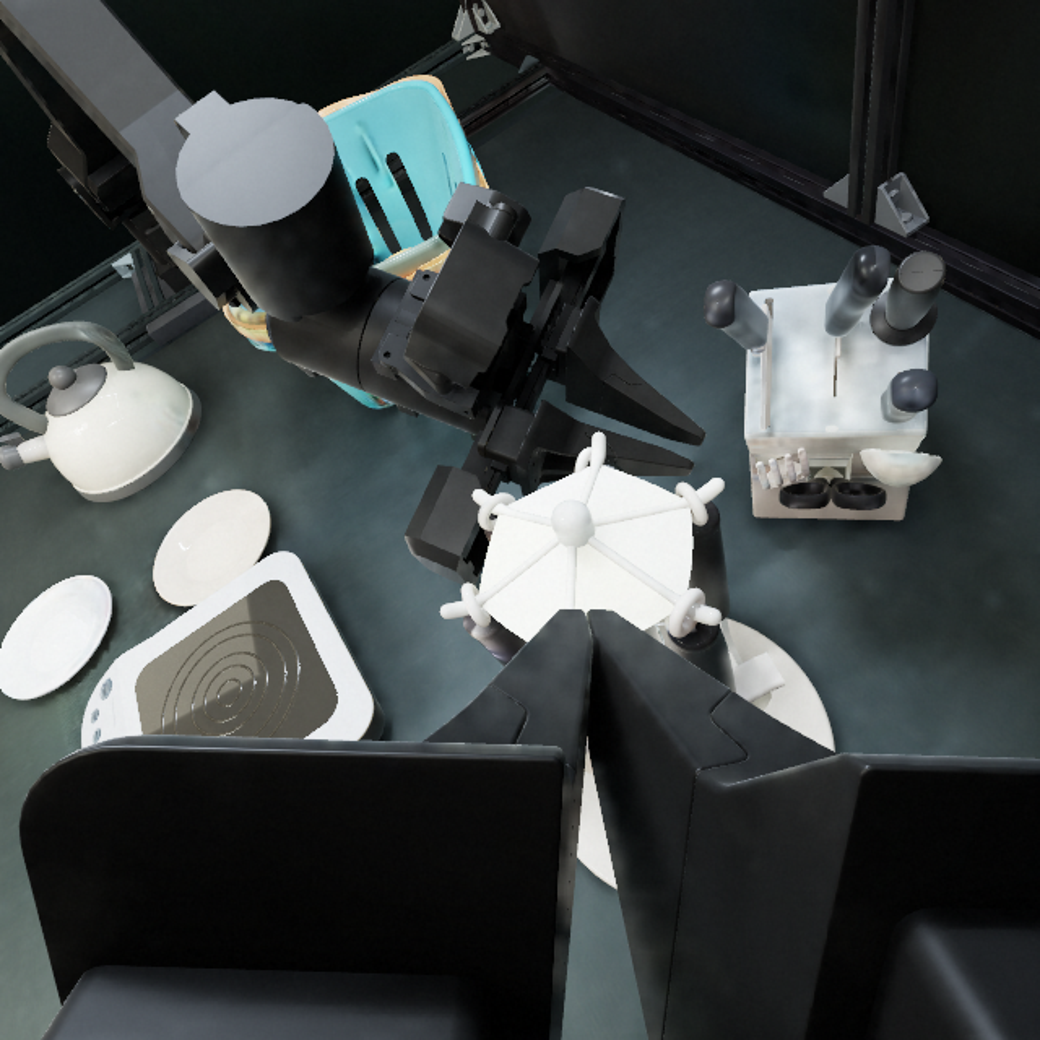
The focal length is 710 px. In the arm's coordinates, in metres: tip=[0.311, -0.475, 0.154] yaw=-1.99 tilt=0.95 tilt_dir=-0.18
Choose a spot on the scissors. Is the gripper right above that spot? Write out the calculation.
Scissors: at (850, 499)
Where the gripper would land: (720, 867)
Error right in the image ~ 0.078 m
Error up in the image ~ 0.132 m
Image right, in the arm's axes = (cos(yaw), sin(yaw)) = (cos(-1.99), sin(-1.99)) = (-0.407, -0.913)
Image up, in the arm's axes = (-sin(yaw), cos(yaw)) = (0.913, -0.407)
Move = error right * image right + error up * image up = 0.078 * (-0.407, -0.913) + 0.132 * (0.913, -0.407) = (0.089, -0.125) m
New position = tip + move = (0.311, -0.475) + (0.089, -0.125) = (0.400, -0.600) m
Distance to move = sqrt(0.089**2 + (-0.125)**2) = 0.153 m
Lined up (within 0.02 m)? 0.153 >= 0.02, so no
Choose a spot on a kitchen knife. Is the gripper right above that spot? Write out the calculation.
Kitchen knife: at (871, 273)
Where the gripper would land: (720, 867)
Error right in the image ~ 0.083 m
Error up in the image ~ 0.154 m
Image right, in the arm's axes = (cos(yaw), sin(yaw)) = (cos(-1.99), sin(-1.99)) = (-0.407, -0.913)
Image up, in the arm's axes = (-sin(yaw), cos(yaw)) = (0.913, -0.407)
Move = error right * image right + error up * image up = 0.083 * (-0.407, -0.913) + 0.154 * (0.913, -0.407) = (0.107, -0.138) m
New position = tip + move = (0.311, -0.475) + (0.107, -0.138) = (0.418, -0.613) m
Distance to move = sqrt(0.107**2 + (-0.138)**2) = 0.175 m
Lined up (within 0.02 m)? 0.175 >= 0.02, so no
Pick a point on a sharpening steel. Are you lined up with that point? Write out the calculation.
Sharpening steel: at (912, 288)
Where the gripper would land: (720, 867)
Error right in the image ~ 0.096 m
Error up in the image ~ 0.151 m
Image right, in the arm's axes = (cos(yaw), sin(yaw)) = (cos(-1.99), sin(-1.99)) = (-0.407, -0.913)
Image up, in the arm's axes = (-sin(yaw), cos(yaw)) = (0.913, -0.407)
Move = error right * image right + error up * image up = 0.096 * (-0.407, -0.913) + 0.151 * (0.913, -0.407) = (0.099, -0.149) m
New position = tip + move = (0.311, -0.475) + (0.099, -0.149) = (0.410, -0.624) m
Distance to move = sqrt(0.099**2 + (-0.149)**2) = 0.179 m
Lined up (within 0.02 m)? 0.179 >= 0.02, so no
